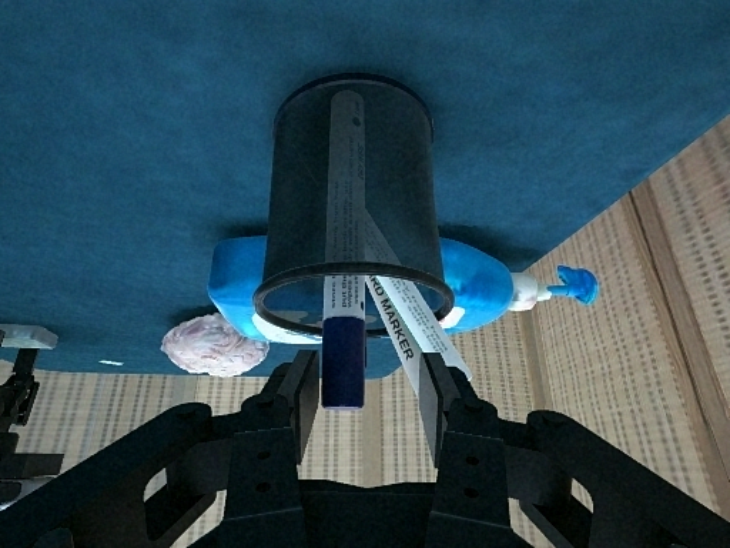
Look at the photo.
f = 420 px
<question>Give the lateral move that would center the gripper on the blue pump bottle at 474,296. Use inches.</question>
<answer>2.9 inches right.</answer>
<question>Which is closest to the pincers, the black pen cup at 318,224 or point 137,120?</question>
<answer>The black pen cup at 318,224.</answer>
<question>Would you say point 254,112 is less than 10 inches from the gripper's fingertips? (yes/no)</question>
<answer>Yes.</answer>
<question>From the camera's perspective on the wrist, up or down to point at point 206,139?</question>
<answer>Up.</answer>
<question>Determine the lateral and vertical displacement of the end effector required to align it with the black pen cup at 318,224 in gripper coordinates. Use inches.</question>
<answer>0.8 inches left, 2.1 inches up.</answer>
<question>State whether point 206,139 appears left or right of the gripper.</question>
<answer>Left.</answer>
